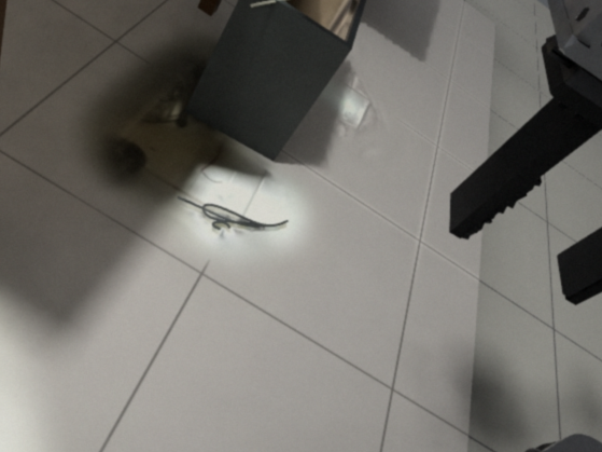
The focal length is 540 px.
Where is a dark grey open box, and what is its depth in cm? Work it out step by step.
Location: (268, 91)
Endpoints: (225, 27), (327, 84)
Size in pixels = sqrt((327 - 225)^2 + (84 - 27)^2) = 117 px
Actual size: about 21.1 cm
Distance from the camera = focal length * actual size / size in pixels = 540 * 21.1 / 117 = 97.4 cm
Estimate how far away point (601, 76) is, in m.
0.18
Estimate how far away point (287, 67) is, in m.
1.00
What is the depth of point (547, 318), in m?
1.32
